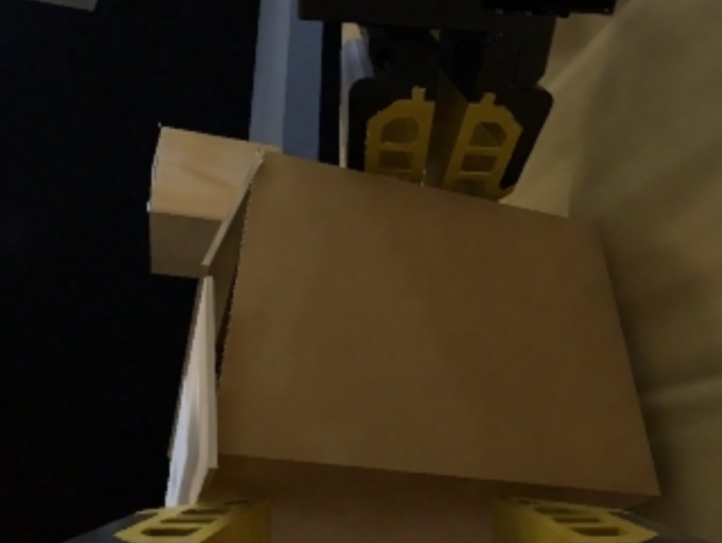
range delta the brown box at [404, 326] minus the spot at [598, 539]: 58 mm
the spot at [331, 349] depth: 157 mm
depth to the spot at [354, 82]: 171 mm
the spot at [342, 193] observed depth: 187 mm
